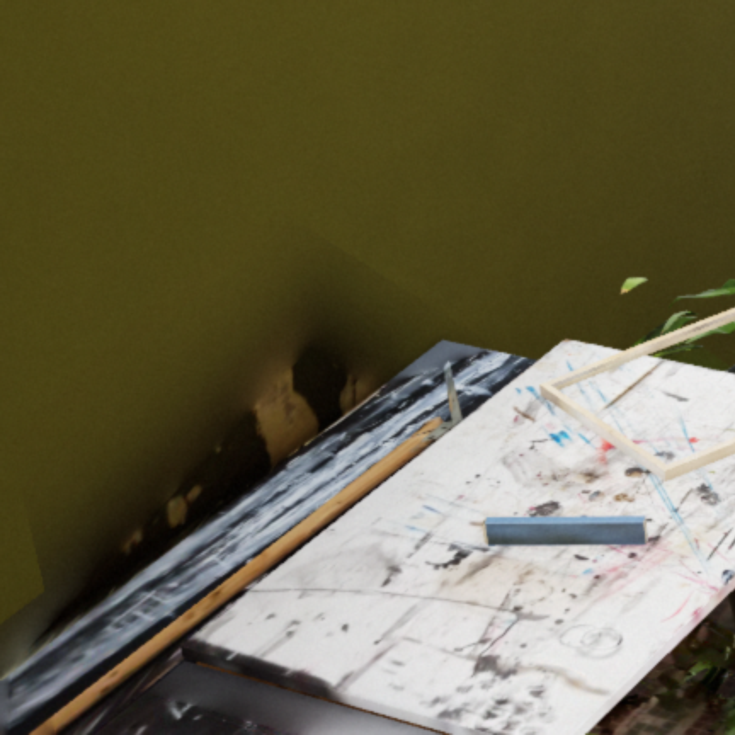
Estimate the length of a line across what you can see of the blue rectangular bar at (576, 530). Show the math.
Real size ~ 22.5 cm
Endpoints: (483, 530), (646, 530)
Size in the image = 646 - 483 = 163 px
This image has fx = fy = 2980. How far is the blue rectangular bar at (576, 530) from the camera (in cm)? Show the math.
Distance from the camera = focal length * real size / size in the image = 2980 * 22.5 / 163 = 411.3 cm
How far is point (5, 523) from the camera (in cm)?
389.0
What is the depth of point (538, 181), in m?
4.834
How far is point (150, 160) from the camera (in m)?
4.009
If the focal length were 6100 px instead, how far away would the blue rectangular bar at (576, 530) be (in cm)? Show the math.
Distance from the camera = focal length * real size / size in the image = 6100 * 22.5 / 163 = 842.0 cm
